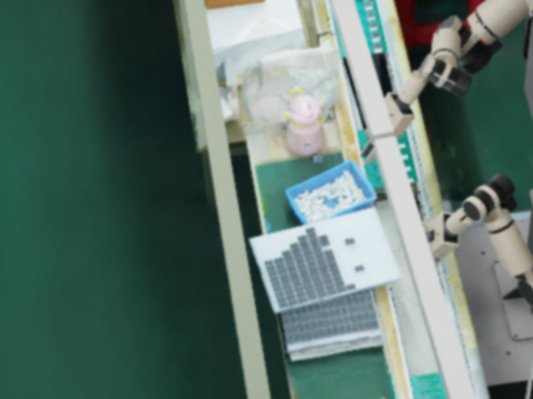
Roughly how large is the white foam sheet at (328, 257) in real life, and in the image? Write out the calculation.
Physical size ≈ 31.8 cm
Edge pixels: (261, 276), (388, 242)
Apparent size = √((388 − 261)² + (276 − 242)²) = 131 px
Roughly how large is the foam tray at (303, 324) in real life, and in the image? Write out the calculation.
Physical size ≈ 21.7 cm
Edge pixels: (284, 328), (375, 313)
Apparent size = √((375 − 284)² + (328 − 313)²) = 92 px
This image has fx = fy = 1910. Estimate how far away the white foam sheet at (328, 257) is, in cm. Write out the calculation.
Depth = focal length × physical size ÷ apparent size = 1910 × 31.8 ÷ 131 = 463.6 cm
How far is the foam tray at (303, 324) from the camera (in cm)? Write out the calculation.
Depth = focal length × physical size ÷ apparent size = 1910 × 21.7 ÷ 92 = 450.5 cm
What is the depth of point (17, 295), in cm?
552.3
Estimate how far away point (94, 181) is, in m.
5.749
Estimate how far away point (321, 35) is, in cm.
508.4
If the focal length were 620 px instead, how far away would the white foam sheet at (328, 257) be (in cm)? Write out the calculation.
Depth = focal length × physical size ÷ apparent size = 620 × 31.8 ÷ 131 = 150.5 cm
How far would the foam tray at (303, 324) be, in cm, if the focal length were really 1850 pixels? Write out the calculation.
Depth = focal length × physical size ÷ apparent size = 1850 × 21.7 ÷ 92 = 436.4 cm
